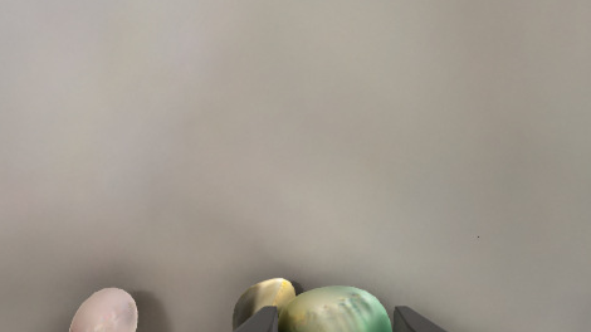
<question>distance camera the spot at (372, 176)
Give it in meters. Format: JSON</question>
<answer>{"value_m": 0.143}</answer>
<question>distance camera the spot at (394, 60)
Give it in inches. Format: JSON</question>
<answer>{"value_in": 5.3}</answer>
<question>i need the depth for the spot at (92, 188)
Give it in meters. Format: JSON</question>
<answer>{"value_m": 0.144}</answer>
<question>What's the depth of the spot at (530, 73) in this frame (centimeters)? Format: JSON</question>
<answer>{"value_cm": 13.2}</answer>
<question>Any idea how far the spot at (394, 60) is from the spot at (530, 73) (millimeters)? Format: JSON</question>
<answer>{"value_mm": 26}</answer>
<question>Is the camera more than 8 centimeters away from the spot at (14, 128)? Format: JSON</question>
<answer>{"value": true}</answer>
